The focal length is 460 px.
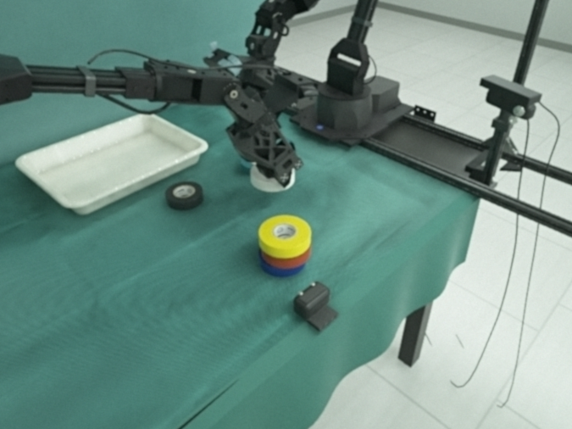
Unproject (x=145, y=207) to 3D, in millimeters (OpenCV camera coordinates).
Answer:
(-249, -15, 849)

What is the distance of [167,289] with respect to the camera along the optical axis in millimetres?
692

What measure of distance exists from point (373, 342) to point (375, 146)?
421 millimetres

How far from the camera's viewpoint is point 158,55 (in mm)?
1121

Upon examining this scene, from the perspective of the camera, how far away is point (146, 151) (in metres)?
1.00

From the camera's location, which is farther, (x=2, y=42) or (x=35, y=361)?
(x=2, y=42)

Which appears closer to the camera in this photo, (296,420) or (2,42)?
(296,420)

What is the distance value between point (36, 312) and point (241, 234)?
1.002 feet

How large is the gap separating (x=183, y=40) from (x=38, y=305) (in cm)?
74.0

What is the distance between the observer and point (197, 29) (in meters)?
1.17

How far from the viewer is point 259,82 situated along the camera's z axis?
84.9 centimetres

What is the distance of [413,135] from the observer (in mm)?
1066

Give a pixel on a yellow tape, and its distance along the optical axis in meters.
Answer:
[292, 226], 0.702 meters

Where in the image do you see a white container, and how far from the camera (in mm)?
(80, 165), 954 mm

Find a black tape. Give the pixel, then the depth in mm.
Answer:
[170,198], 833 mm

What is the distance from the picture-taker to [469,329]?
1529mm

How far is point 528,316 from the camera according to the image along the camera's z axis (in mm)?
1565

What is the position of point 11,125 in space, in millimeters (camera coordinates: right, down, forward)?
(-545, -180, 957)

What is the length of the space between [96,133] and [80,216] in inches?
9.57

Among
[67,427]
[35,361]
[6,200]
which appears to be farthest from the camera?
[6,200]
